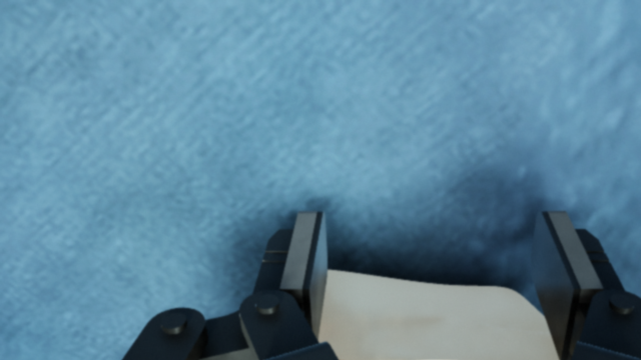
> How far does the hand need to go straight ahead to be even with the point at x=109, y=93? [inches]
about 0.4 in
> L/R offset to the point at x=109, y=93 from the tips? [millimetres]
84 mm to the left
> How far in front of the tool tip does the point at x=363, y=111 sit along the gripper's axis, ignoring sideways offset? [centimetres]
about 1.1 cm
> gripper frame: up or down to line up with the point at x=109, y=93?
up
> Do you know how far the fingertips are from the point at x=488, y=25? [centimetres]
about 5.9 cm
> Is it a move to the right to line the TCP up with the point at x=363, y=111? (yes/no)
no
